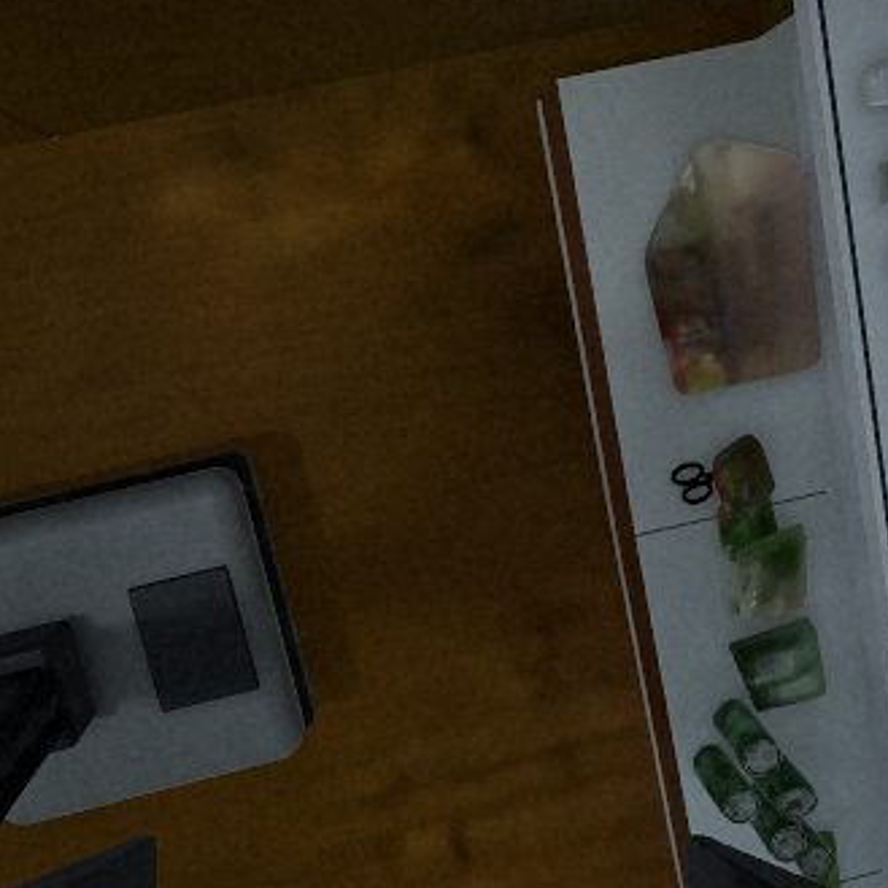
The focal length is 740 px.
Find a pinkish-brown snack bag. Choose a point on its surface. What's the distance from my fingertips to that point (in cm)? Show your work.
Where the fingertips would meet: pixel (422, 873), depth ≈ 12.5 cm
Pinkish-brown snack bag: pixel (754, 233), depth ≈ 112.1 cm
Ahead = object depth - fingertip depth = 112.1 - 12.5 = 99.6 cm
Right of the fingertips ≈ 49.2 cm
Down from the fingertips ≈ -29.1 cm
Total distance = √(ahead² + right² + down²) = √(99.6² + 49.2² + (-29.1)²) = 114.8 cm
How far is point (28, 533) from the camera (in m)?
1.082
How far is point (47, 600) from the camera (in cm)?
109.0
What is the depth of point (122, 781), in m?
1.128
